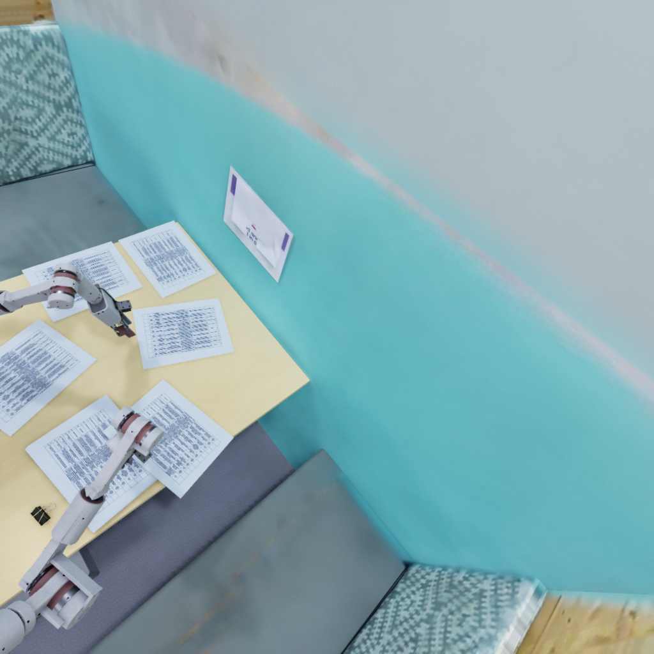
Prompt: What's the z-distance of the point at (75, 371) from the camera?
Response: 1.19 meters

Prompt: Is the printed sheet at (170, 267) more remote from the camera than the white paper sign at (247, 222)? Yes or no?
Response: Yes

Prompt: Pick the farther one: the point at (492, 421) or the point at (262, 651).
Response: The point at (262, 651)

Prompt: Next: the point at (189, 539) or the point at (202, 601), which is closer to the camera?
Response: The point at (202, 601)

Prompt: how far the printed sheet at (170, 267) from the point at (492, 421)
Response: 1.15 meters

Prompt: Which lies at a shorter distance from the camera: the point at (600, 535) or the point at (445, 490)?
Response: The point at (600, 535)

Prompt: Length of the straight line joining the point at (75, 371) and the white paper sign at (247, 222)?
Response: 0.66 meters

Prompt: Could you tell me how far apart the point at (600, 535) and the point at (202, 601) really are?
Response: 1.10 meters

